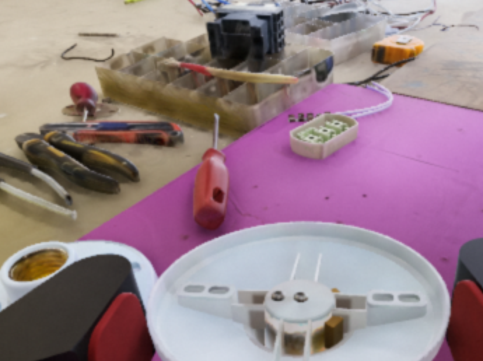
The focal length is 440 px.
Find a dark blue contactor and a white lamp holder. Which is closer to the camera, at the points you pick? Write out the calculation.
Dark blue contactor: at (238, 38), depth ≈ 52.8 cm
White lamp holder: at (373, 294), depth ≈ 17.2 cm
Depths: 17.2 < 52.8
Closer: white lamp holder
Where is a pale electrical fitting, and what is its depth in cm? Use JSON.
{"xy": [312, 140], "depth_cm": 40.9}
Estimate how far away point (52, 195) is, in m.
0.399
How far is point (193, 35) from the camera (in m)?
0.816
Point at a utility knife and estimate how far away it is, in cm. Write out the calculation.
Position in the image: (109, 135)
Opposite edges: (39, 128), (183, 135)
Size in pixels = √((183 - 39)² + (135 - 128)²) = 144 px
True size ≈ 15.9 cm
Depth = focal length · true size / size in pixels = 440 · 15.9 / 144 = 48.6 cm
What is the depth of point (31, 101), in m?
0.572
